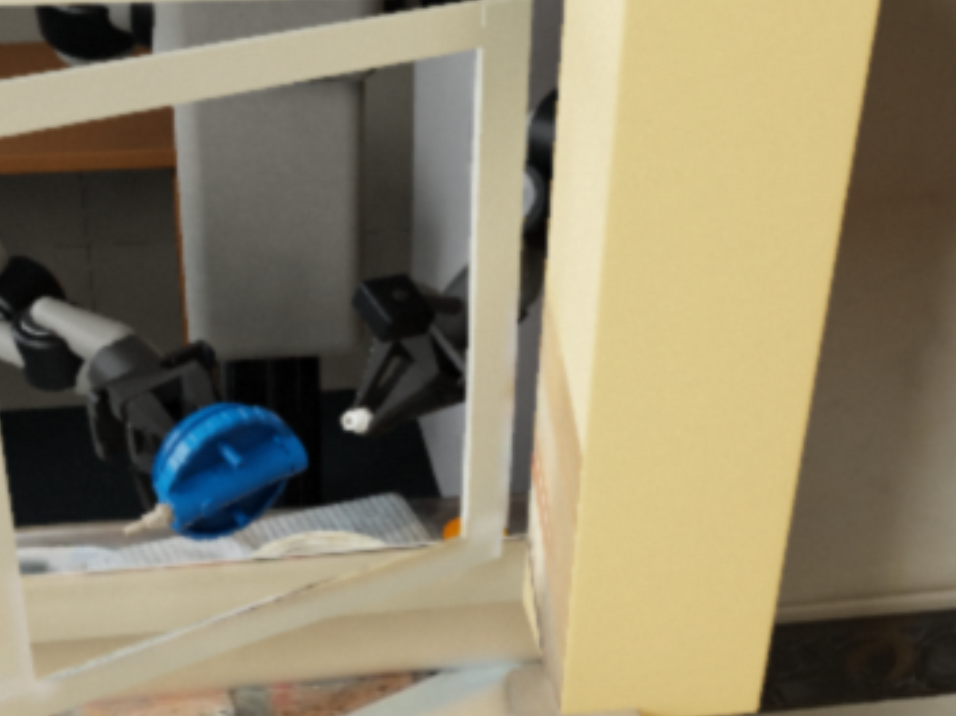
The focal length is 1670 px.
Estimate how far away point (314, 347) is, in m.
1.60
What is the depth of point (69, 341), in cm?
125.9
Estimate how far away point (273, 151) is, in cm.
148.9
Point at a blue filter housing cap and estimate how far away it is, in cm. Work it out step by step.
Position in the image: (224, 442)
Edge pixels: (174, 515), (275, 415)
Apparent size = sqrt((275 - 174)**2 + (515 - 415)**2) = 142 px
Actual size ~ 10.0 cm
Depth = focal length * actual size / apparent size = 1670 * 10.0 / 142 = 117.6 cm
